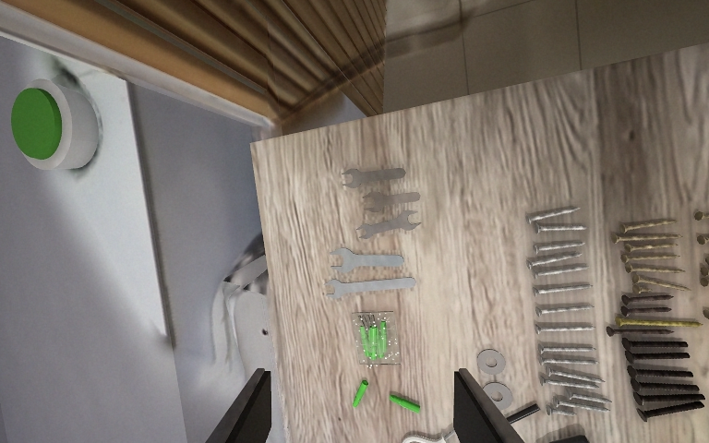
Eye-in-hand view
[request] Which is closer to the hand's fingertips, the spot at pixel [267, 305] or the black screw located at [666, 398]? Return JSON.
[reply] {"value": "spot at pixel [267, 305]"}
[request] Give the straight-line distance between the green-topped cylinder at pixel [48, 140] and the tool tip. Measure in inches. Return JSON.
[reply] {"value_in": 11.7}
[request] Quick check: the spot at pixel [42, 137] or the spot at pixel [270, 346], which is closer to the claw? Return JSON.
[reply] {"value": "spot at pixel [270, 346]"}
